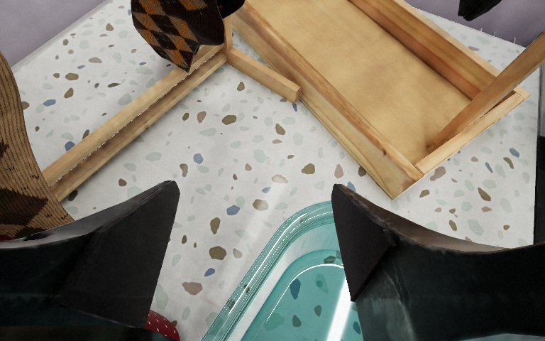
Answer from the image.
Q1. how far is the wooden clothes rack seen at (244,61) from point (442,225) in real life
In centimetres, please.
A1. 33.5 cm

Q2. How far do you reckon point (287,206) is from point (413,208)? In centimetres, please.
A2. 15.4 cm

Q3. Not the pixel distance, the real one: how far is point (178,278) from point (230,241)? In centimetres, please.
A3. 6.3 cm

Q4. camera distance: the wooden clothes rack seen at (244,61) less than point (442,225)?
A4. no

Q5. What's the additional depth of point (388,105) compared with point (178,278)? In centimetres, please.
A5. 12.1 cm

Q6. Could you estimate how far point (413,208) is from the camera? In centimetres, please.
A6. 33.7 cm

